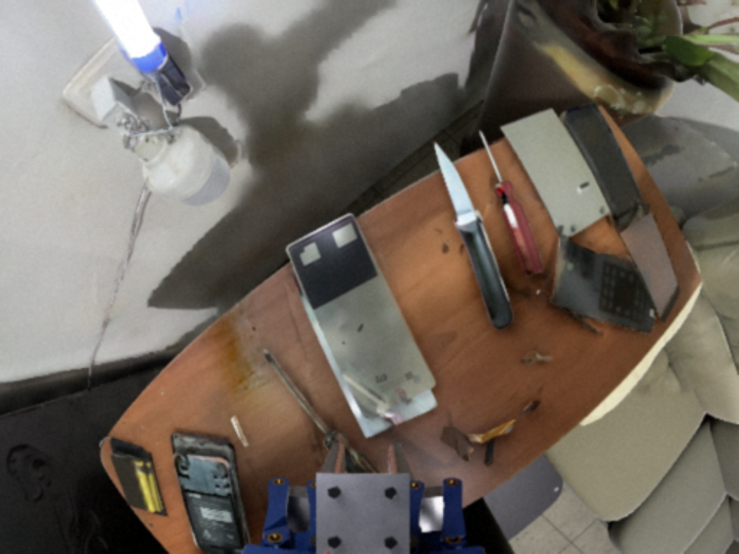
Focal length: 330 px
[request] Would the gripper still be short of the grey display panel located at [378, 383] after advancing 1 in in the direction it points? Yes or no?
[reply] yes
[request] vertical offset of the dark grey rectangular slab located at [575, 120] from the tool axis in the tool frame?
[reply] up 11.2 in
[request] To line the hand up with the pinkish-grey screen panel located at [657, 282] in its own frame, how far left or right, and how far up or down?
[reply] right 12.1 in, then up 4.6 in
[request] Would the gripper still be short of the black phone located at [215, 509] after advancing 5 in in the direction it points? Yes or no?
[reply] no
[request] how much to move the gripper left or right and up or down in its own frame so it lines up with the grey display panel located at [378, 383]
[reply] right 0.4 in, then up 1.4 in
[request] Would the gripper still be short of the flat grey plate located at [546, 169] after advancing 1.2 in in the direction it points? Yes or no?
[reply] yes
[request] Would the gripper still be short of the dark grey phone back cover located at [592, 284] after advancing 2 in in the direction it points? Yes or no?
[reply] yes
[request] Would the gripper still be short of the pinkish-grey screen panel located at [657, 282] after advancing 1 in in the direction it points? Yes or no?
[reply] yes
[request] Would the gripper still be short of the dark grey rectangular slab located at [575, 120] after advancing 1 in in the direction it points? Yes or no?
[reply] yes
